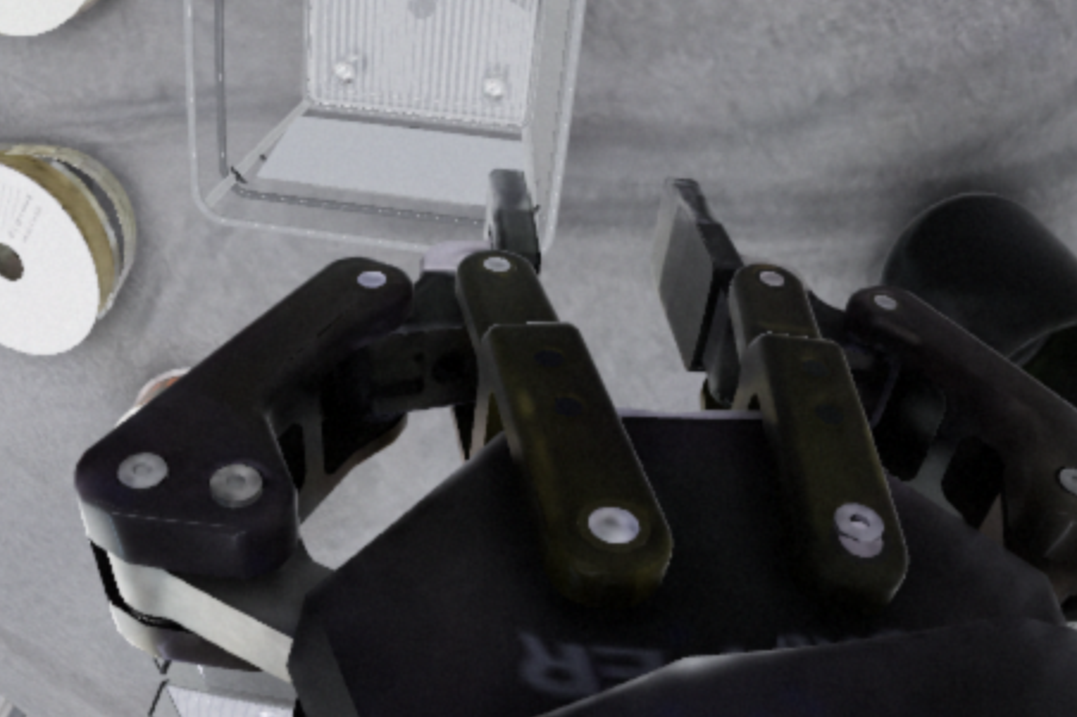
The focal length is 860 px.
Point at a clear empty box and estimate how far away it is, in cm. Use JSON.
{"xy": [351, 63], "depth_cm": 28.5}
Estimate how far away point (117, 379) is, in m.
0.40
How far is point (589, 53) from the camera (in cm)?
29.5
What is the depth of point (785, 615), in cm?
7.3
